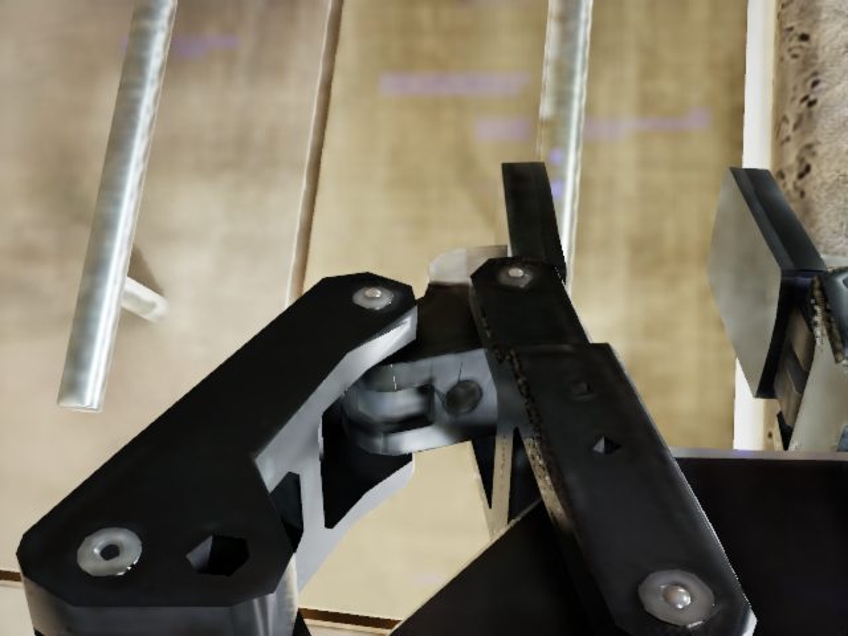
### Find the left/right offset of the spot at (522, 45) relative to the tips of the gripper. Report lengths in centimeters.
0.8 centimetres left

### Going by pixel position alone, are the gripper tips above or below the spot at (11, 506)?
above

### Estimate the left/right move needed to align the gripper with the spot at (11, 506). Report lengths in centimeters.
16.3 centimetres left

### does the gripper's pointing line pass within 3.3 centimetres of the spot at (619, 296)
no

